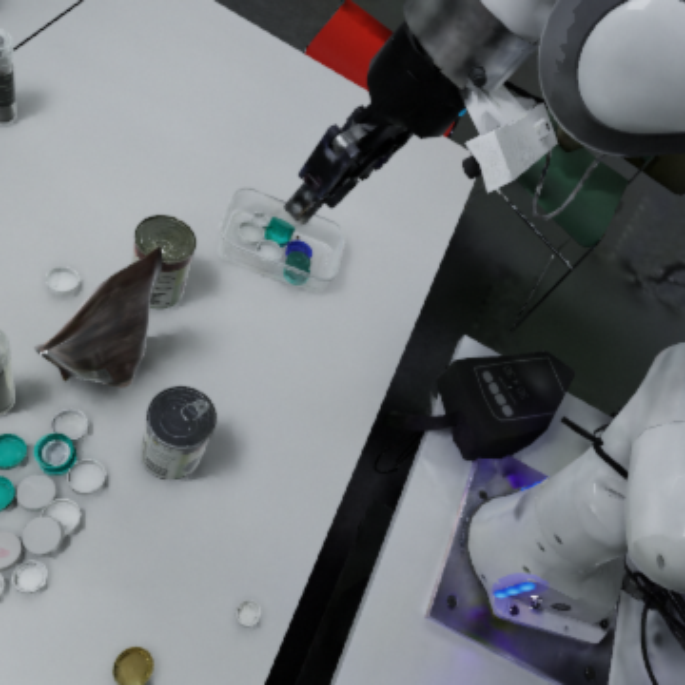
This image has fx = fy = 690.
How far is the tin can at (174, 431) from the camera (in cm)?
73.2
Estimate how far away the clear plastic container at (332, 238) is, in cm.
100.8
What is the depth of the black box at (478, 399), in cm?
97.3
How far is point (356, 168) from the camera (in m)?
0.530
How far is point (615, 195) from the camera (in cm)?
194.9
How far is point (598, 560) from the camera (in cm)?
75.3
